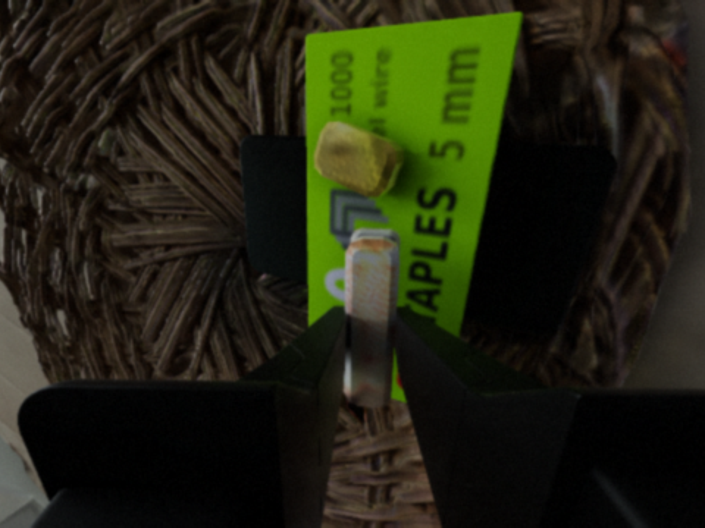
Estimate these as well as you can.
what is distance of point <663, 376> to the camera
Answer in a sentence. It's roughly 16.6 cm from the lens.
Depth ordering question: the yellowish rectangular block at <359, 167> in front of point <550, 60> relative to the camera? yes
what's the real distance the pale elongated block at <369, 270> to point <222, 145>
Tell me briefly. roughly 14.9 cm
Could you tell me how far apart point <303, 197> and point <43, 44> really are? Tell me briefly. approx 17.7 cm
